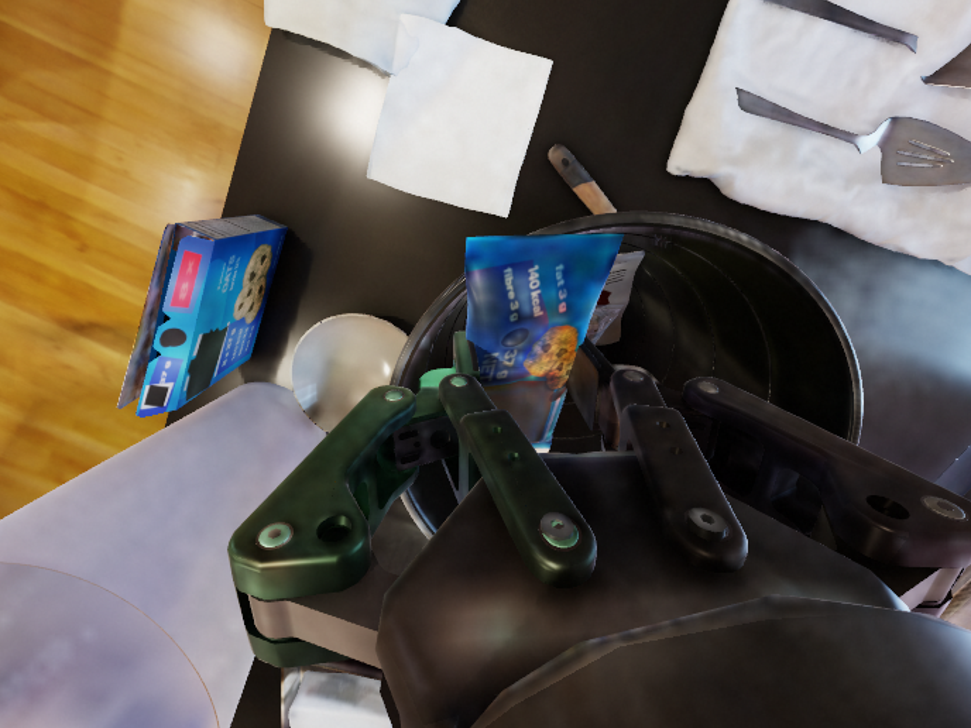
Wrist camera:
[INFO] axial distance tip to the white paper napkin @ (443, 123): 361 millimetres
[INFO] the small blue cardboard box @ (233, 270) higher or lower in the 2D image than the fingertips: higher
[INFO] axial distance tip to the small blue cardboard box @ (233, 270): 279 millimetres
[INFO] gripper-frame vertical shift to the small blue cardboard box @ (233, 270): down: 39 millimetres
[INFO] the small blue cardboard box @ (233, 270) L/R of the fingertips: left
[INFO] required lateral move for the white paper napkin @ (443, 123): left
